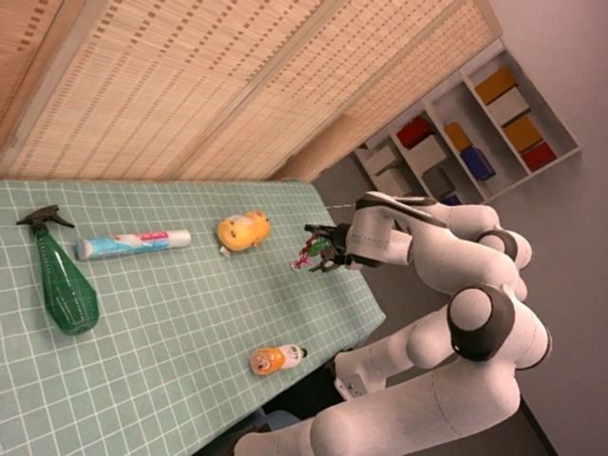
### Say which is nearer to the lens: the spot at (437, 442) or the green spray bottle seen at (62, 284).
The spot at (437, 442).

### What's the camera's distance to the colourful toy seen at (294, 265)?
1.267 m.

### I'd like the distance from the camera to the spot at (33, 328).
0.800 m.

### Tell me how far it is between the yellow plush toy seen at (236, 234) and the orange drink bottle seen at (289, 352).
0.384 m.

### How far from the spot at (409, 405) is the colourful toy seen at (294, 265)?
0.641 m.

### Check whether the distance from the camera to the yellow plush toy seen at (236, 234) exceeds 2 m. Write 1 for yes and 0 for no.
0

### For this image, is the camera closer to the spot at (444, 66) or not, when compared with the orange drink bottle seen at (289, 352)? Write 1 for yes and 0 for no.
0

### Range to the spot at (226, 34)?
0.856 m.

